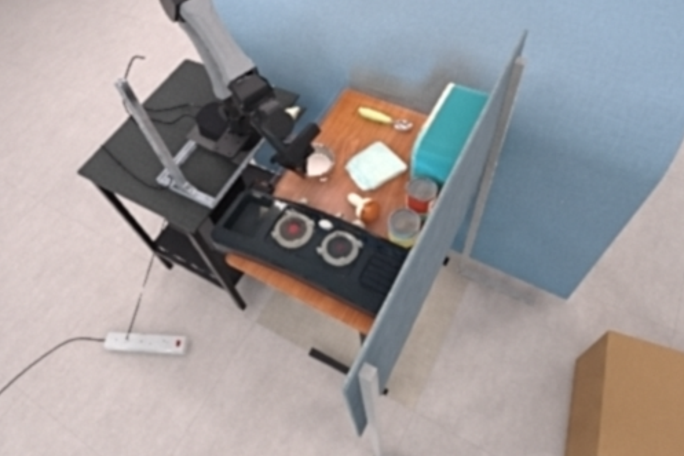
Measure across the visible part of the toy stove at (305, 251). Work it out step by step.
Real size: about 16.5 cm
Edges: (293, 279), (324, 211)
Size in pixels = sqrt((324 - 293)^2 + (279 - 211)^2) = 75 px
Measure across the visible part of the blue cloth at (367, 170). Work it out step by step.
Real size: about 11.9 cm
Edges: (353, 179), (394, 154)
Size in pixels = sqrt((394 - 353)^2 + (179 - 154)^2) = 48 px
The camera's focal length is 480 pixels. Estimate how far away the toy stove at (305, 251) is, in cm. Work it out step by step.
Distance from the camera = focal length * real size / size in pixels = 480 * 16.5 / 75 = 105.6 cm
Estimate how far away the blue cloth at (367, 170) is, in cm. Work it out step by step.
Distance from the camera = focal length * real size / size in pixels = 480 * 11.9 / 48 = 119.0 cm
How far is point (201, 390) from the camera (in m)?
1.613
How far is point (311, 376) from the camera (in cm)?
158.8
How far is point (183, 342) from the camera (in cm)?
168.1
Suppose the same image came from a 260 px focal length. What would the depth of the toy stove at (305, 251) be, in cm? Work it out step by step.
Distance from the camera = focal length * real size / size in pixels = 260 * 16.5 / 75 = 57.2 cm
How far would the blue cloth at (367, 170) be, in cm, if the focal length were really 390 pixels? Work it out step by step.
Distance from the camera = focal length * real size / size in pixels = 390 * 11.9 / 48 = 96.7 cm
